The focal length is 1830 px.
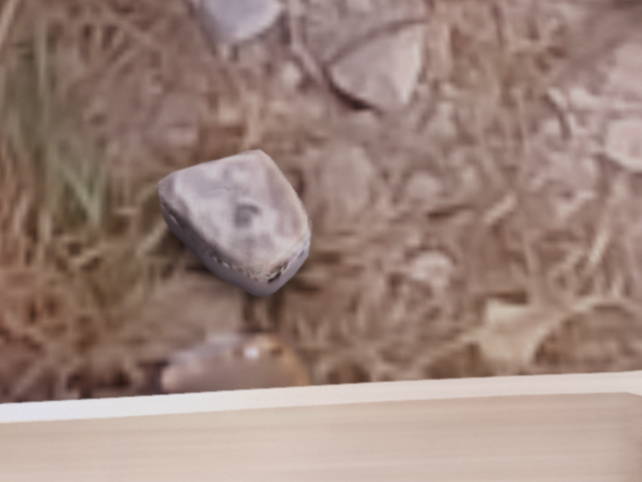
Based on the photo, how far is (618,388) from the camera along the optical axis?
46.3 centimetres

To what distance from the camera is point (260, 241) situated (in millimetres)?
498

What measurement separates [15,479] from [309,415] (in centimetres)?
7.7

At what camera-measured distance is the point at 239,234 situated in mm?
499

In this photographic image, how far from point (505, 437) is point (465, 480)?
0.60 inches

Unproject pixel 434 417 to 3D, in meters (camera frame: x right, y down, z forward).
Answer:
(0.029, 0.045, 0.463)

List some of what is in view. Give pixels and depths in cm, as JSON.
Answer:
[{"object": "small grey stone", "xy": [207, 206], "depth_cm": 50.2}]

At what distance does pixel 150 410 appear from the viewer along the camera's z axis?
17.98 inches

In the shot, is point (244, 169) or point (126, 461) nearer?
point (126, 461)

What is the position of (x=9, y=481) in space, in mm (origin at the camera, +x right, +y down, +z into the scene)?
(-79, 61, 464)

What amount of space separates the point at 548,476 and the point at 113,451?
0.112 m

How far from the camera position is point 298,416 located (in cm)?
46.0

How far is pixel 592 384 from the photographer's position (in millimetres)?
463

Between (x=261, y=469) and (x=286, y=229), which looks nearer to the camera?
(x=261, y=469)

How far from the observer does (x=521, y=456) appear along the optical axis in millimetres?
470

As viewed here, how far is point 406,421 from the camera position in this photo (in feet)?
1.520

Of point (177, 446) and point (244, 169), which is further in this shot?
point (244, 169)
